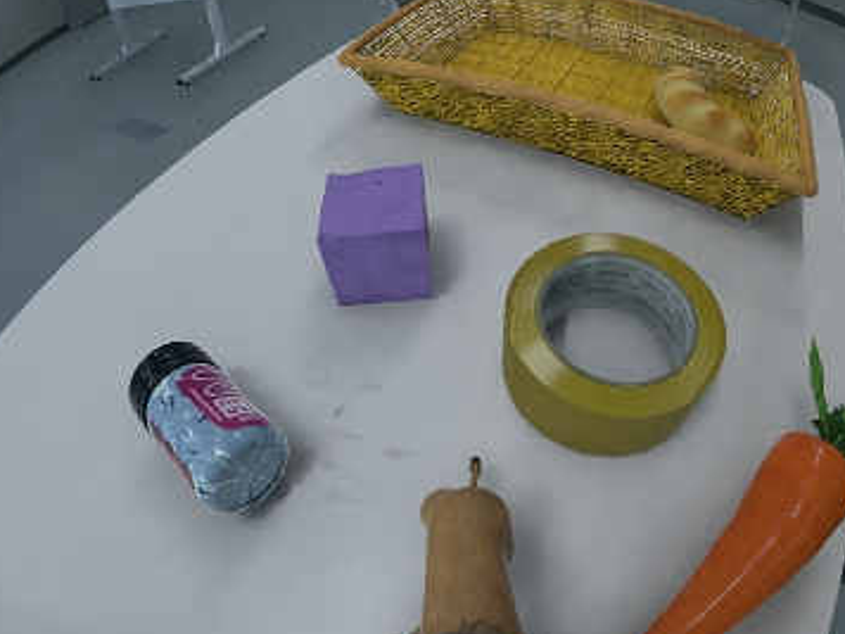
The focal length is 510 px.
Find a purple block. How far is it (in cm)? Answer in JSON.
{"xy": [359, 255], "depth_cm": 27.2}
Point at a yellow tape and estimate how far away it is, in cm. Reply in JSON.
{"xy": [694, 340], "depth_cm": 23.0}
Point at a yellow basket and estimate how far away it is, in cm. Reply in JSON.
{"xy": [506, 65], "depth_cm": 49.7}
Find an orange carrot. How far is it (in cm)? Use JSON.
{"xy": [777, 549], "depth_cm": 16.9}
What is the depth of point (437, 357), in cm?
28.2
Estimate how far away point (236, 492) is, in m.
0.207
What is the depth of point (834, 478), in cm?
17.5
